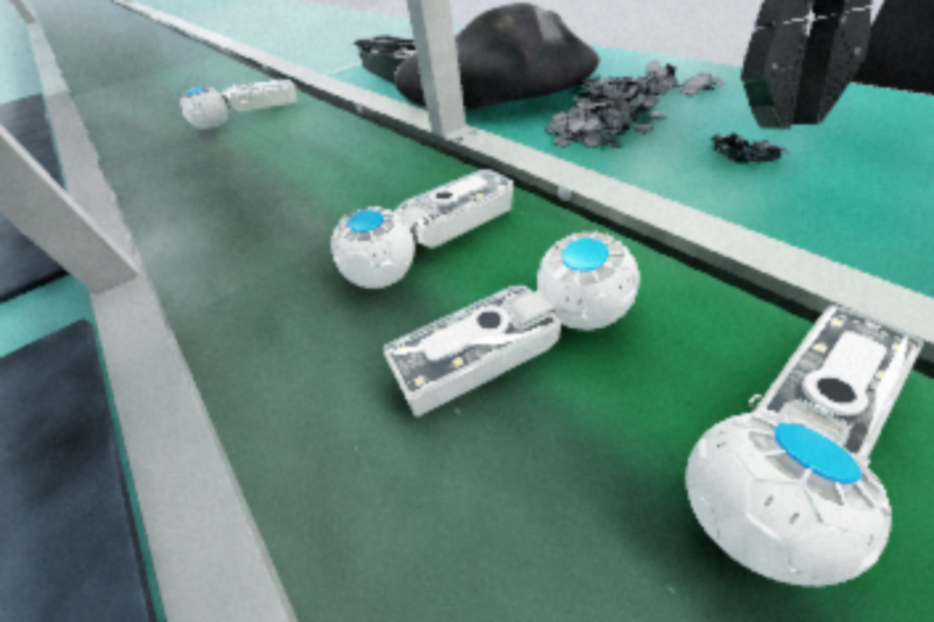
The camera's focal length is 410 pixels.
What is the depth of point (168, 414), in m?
0.259
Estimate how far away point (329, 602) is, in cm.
19.1
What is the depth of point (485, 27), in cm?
49.8
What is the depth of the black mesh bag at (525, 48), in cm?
51.2
